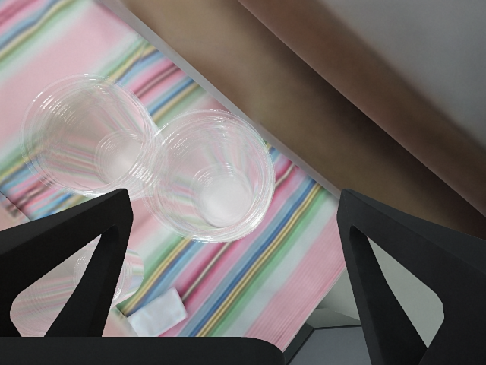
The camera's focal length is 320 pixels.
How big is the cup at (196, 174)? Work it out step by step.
Real size ≈ 6.6 cm
Edge pixels: (138, 174), (271, 174)
Size in the image = 271 - 138 = 133 px
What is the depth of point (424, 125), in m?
0.110
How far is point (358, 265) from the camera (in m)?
0.102
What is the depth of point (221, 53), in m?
0.253
